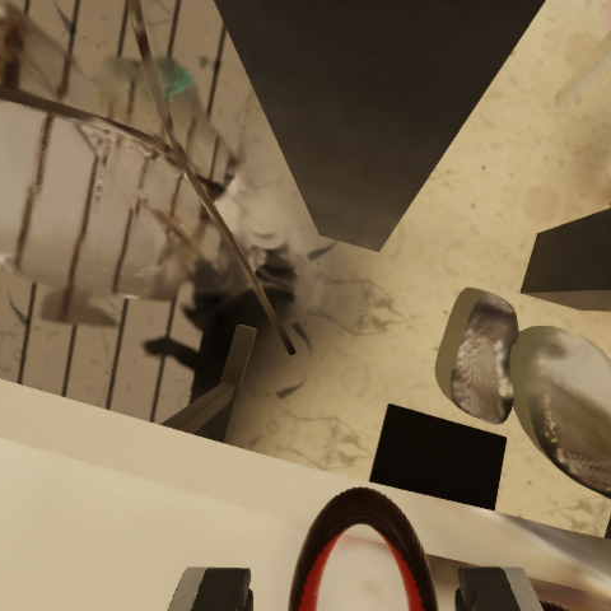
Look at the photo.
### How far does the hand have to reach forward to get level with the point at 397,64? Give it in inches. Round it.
About 6 in

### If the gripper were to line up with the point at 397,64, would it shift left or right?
Right

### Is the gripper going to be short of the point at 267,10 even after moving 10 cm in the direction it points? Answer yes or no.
Yes

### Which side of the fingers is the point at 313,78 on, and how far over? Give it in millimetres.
22 mm left

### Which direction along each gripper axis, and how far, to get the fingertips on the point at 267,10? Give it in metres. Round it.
0.04 m left, 0.17 m up, 0.15 m forward

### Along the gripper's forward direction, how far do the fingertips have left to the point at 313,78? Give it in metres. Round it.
About 0.19 m

